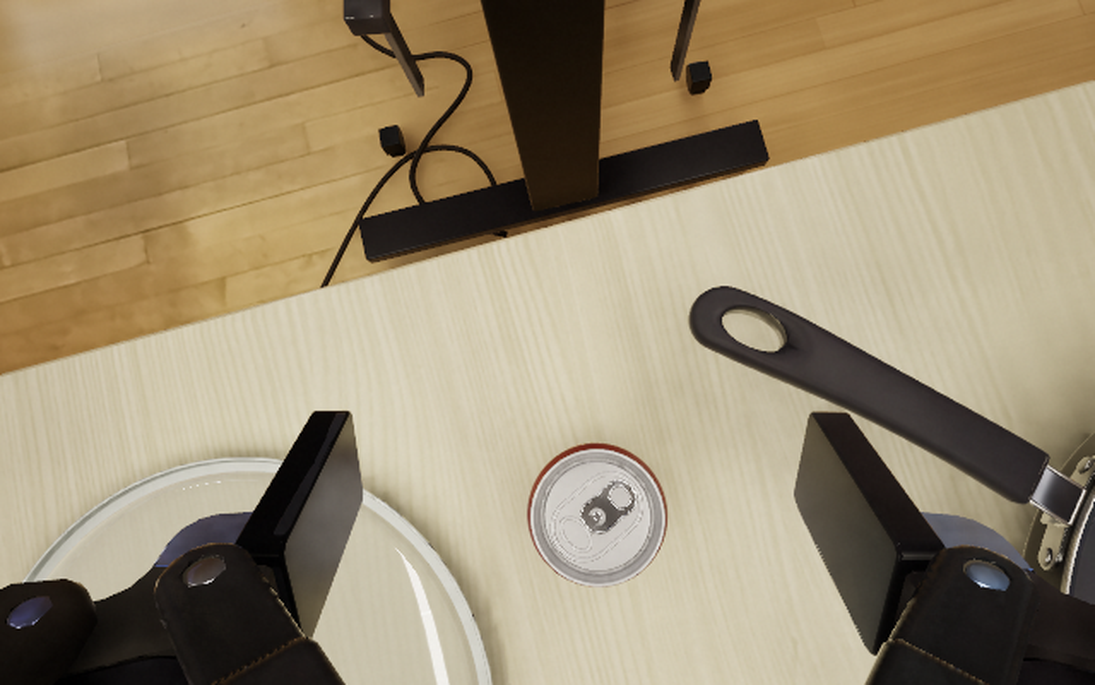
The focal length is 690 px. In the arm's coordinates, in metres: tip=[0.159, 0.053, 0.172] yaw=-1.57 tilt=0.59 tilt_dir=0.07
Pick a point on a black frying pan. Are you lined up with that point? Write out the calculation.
Black frying pan: pixel (1015, 459)
Spot straight below the gripper: (579, 430)
Error right in the picture ~ 0.185 m
Error up in the picture ~ -0.014 m
Picture right, in the arm's axes = (cos(yaw), sin(yaw)) = (cos(-1.57), sin(-1.57)) = (0.001, -1.000)
Picture up, in the arm's axes = (-sin(yaw), cos(yaw)) = (1.000, 0.001)
Move = error right * picture right + error up * picture up = 0.185 * (0.001, -1.000) + (-0.014) * (1.000, 0.001) = (-0.014, -0.185) m
Target = tip + move = (0.159, 0.053) + (-0.014, -0.185) = (0.145, -0.132) m
Length of the move = sqrt((-0.014)**2 + (-0.185)**2) = 0.186 m
Lined up (within 0.02 m)? 0.186 >= 0.02, so no
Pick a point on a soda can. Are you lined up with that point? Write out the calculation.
Soda can: pixel (608, 499)
Spot straight below the gripper: (579, 430)
Error right in the picture ~ 0.012 m
Error up in the picture ~ -0.028 m
Picture right, in the arm's axes = (cos(yaw), sin(yaw)) = (cos(-1.57), sin(-1.57)) = (0.001, -1.000)
Picture up, in the arm's axes = (-sin(yaw), cos(yaw)) = (1.000, 0.001)
Move = error right * picture right + error up * picture up = 0.012 * (0.001, -1.000) + (-0.028) * (1.000, 0.001) = (-0.028, -0.012) m
Target = tip + move = (0.159, 0.053) + (-0.028, -0.012) = (0.131, 0.041) m
Length of the move = sqrt((-0.028)**2 + (-0.012)**2) = 0.030 m
Lined up (within 0.02 m)? 0.030 >= 0.02, so no
